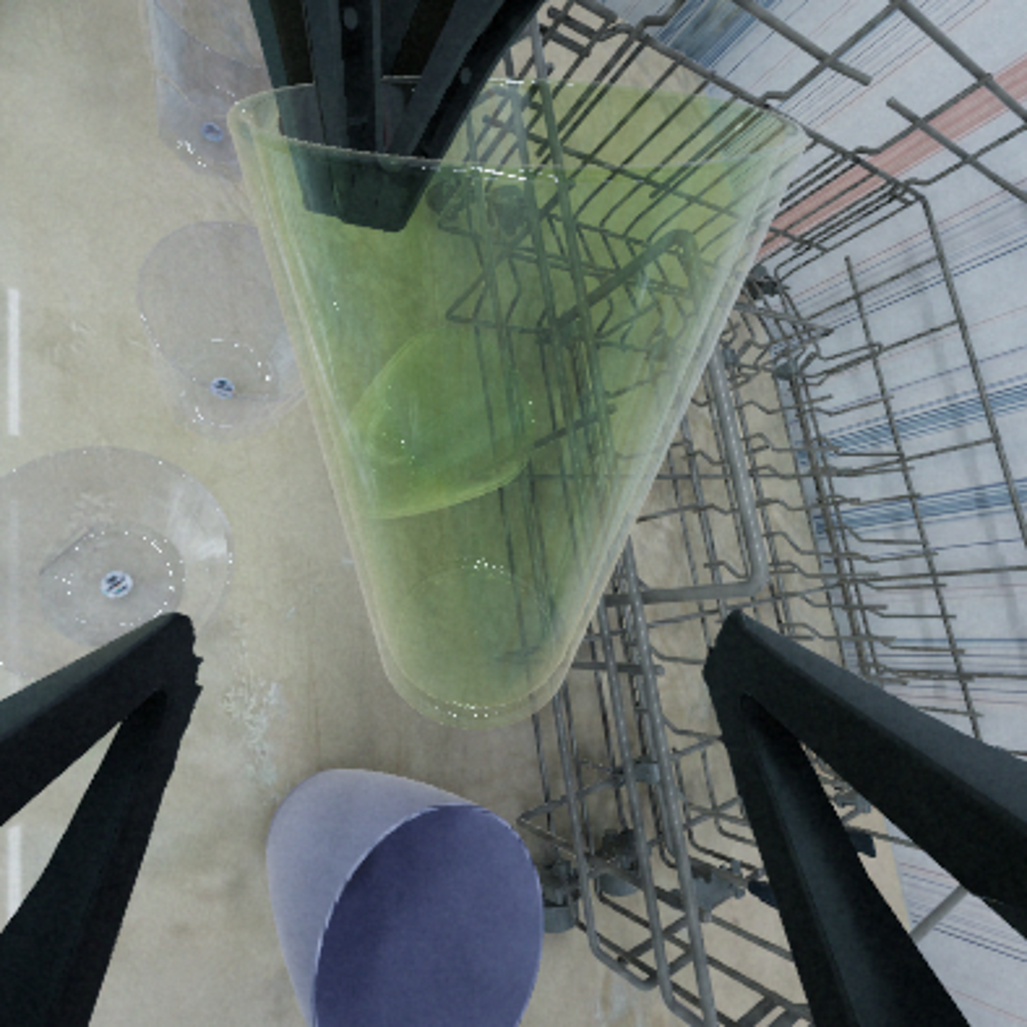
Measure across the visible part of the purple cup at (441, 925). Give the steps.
Real span ~ 9.1 cm
Endpoints: (287, 964), (541, 900)
Span in the image = sqrt((541 - 287)**2 + (964 - 900)**2) = 262 px
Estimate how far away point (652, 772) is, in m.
0.344
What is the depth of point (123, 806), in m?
0.076
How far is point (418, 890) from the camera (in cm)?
26.0
